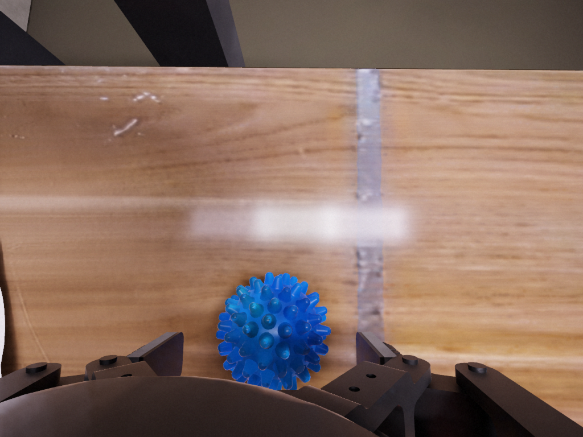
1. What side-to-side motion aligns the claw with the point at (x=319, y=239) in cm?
Roughly 3.1 cm right for the point at (x=319, y=239).
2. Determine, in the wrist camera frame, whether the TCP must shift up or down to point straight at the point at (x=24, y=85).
Looks like up.
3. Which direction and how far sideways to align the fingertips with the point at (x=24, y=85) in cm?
Just about 20.5 cm left.
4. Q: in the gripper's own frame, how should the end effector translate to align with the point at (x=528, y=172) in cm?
19.3 cm right and 11.1 cm up, then it's aligned.
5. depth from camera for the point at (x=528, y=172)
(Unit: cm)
It's about 20.9 cm away.
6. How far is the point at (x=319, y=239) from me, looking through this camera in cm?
It's 20.3 cm away.
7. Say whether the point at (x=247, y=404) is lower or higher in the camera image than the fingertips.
In the camera image, the point at (x=247, y=404) appears lower than the fingertips.
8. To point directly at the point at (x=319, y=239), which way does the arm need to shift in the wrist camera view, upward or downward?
That's a move up.
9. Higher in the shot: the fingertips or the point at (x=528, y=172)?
In the shot, the point at (x=528, y=172) appears higher than the fingertips.
